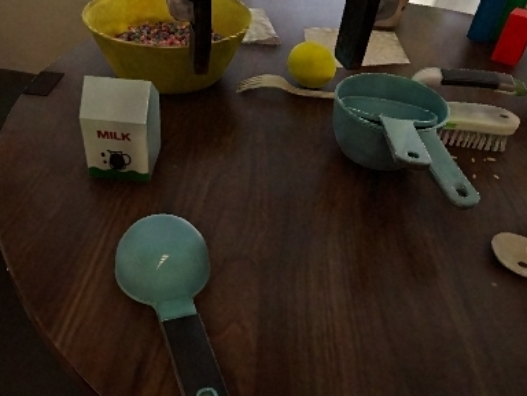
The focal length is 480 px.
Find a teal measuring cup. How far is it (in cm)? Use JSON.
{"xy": [352, 134], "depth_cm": 38.2}
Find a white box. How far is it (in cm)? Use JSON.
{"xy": [135, 118], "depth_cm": 35.0}
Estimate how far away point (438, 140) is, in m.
0.355
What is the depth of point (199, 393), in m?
0.234
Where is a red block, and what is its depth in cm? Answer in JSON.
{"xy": [526, 25], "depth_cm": 55.8}
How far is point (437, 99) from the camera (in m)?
0.402
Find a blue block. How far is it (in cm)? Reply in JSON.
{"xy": [485, 25], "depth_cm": 62.7}
